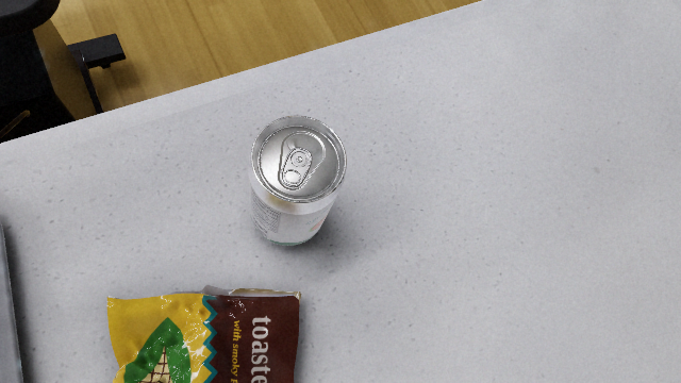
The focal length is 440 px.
The camera depth at the silver soda can at (296, 155) is 0.247 meters.
The spot at pixel (308, 38) has a depth from the camera of 1.433 meters.
Seen from the camera, the spot at pixel (72, 149) lies at a depth of 0.328 meters.
From the viewpoint of this photo, the spot at pixel (14, 275) is 0.292 meters away.
The distance from the camera to the spot at pixel (46, 149) is 0.324 meters.
The segment joining the spot at pixel (72, 149) and the silver soda can at (296, 155) has a length of 0.194 meters.
The range from the camera to the spot at pixel (485, 238) is 0.365 meters.
